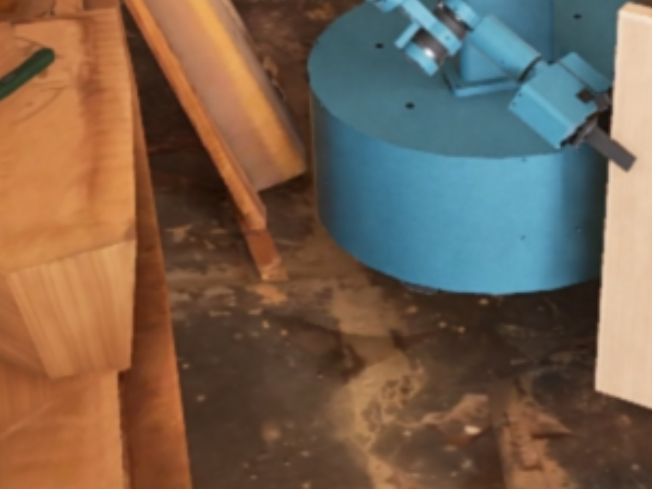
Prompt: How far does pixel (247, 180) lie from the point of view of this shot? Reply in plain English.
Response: I'd say 11.5 ft.

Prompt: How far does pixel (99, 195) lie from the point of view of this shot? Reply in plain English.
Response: I'd say 8.1 ft.

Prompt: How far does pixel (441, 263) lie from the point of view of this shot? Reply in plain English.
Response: I'd say 10.7 ft.

